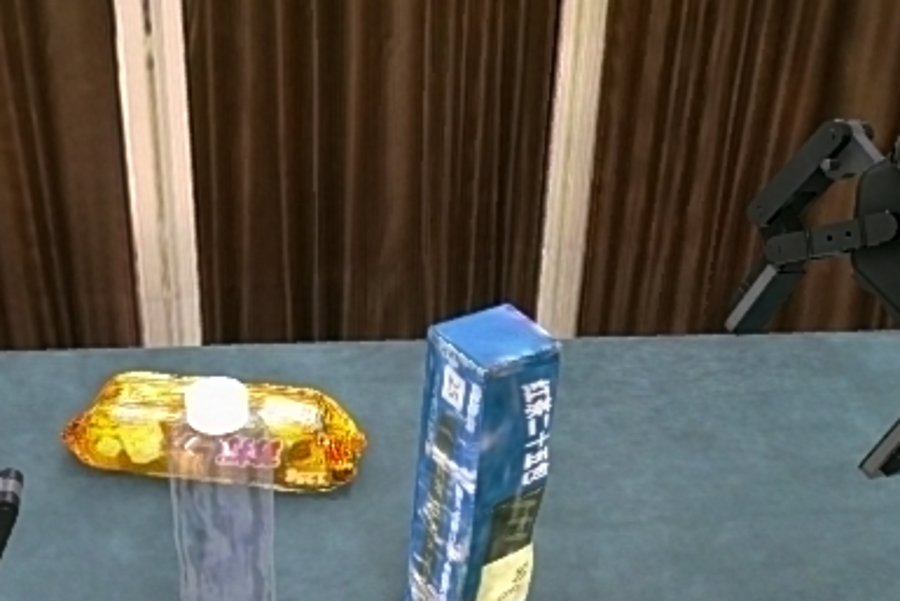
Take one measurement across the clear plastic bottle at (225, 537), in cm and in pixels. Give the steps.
Physical size ≈ 5.4 cm
Opposite edges: (175, 542), (273, 534)
Size in the image = √((273 - 175)² + (542 - 534)²) = 98 px
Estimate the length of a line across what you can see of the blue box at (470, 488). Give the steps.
Physical size ≈ 7.0 cm
Opposite edges: (416, 484), (541, 495)
Size in the image = √((541 - 416)² + (495 - 484)²) = 125 px
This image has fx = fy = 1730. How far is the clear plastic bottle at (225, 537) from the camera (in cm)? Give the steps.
Distance = focal length × physical size / size in the image = 1730 × 5.4 / 98 = 95.3 cm
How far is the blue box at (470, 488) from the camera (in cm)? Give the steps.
Distance = focal length × physical size / size in the image = 1730 × 7.0 / 125 = 96.9 cm
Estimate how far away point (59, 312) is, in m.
1.541
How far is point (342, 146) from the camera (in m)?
1.595
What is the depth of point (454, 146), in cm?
169.4
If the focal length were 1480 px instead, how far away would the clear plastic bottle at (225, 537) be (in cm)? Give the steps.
Distance = focal length × physical size / size in the image = 1480 × 5.4 / 98 = 81.6 cm
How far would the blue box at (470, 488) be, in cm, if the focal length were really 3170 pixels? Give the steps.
Distance = focal length × physical size / size in the image = 3170 × 7.0 / 125 = 177.5 cm
